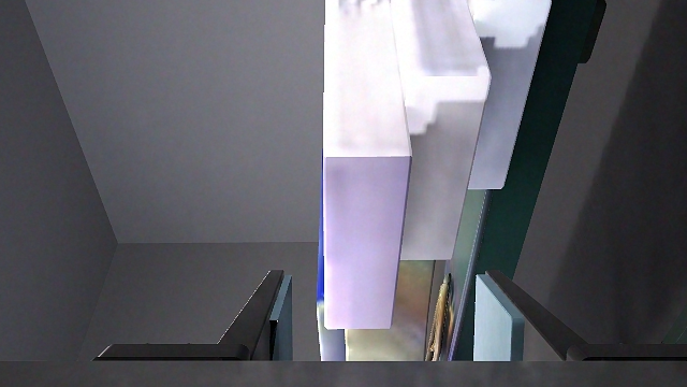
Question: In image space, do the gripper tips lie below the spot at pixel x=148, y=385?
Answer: nope

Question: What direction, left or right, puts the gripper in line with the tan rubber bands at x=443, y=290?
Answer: right

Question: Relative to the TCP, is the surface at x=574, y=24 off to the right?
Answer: yep

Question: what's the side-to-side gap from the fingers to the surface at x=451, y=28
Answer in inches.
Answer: right by 1.2 in

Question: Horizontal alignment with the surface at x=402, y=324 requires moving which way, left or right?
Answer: right

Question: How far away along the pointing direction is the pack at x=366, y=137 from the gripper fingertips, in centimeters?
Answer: 3.7 cm

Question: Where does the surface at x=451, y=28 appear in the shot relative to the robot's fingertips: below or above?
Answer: above

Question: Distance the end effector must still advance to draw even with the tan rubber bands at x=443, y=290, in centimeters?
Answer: 26.3 cm

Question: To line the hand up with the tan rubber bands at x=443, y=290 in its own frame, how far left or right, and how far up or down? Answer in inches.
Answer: right by 2.5 in and down by 2.9 in

